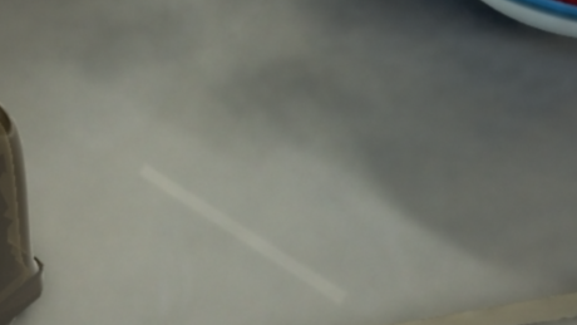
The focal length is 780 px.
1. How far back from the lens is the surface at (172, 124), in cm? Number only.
26.7
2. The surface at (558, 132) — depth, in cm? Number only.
24.9
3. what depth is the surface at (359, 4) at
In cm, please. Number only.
27.0
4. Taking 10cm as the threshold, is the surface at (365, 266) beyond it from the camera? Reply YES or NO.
YES
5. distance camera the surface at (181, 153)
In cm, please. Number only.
26.3
